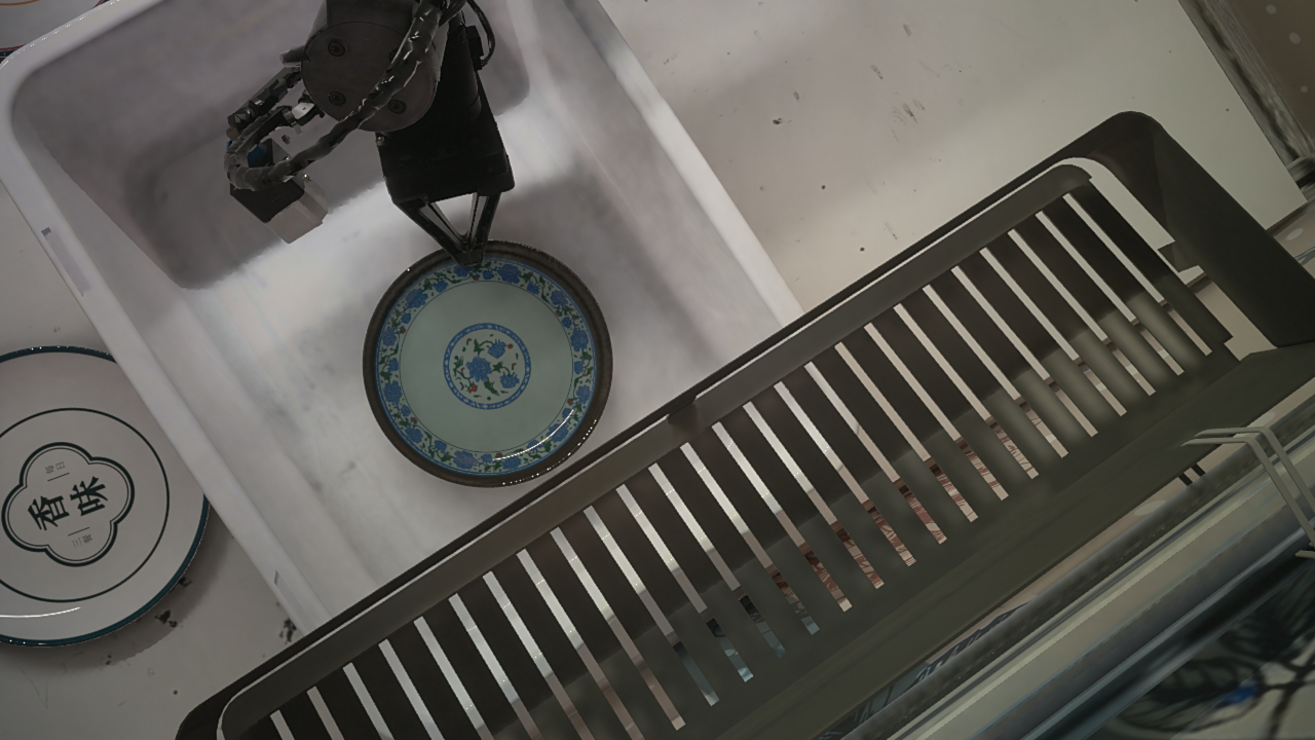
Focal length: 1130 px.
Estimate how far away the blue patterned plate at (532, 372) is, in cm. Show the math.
Actual size ≈ 15.2 cm
Edge pixels: (364, 388), (611, 341)
Size in pixels = √((611 − 364)² + (388 − 341)²) = 251 px
Depth = focal length × actual size ÷ size in pixels = 1130 × 15.2 ÷ 251 = 68.4 cm
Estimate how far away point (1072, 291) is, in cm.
44.4
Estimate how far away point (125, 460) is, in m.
0.699
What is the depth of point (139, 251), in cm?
67.0
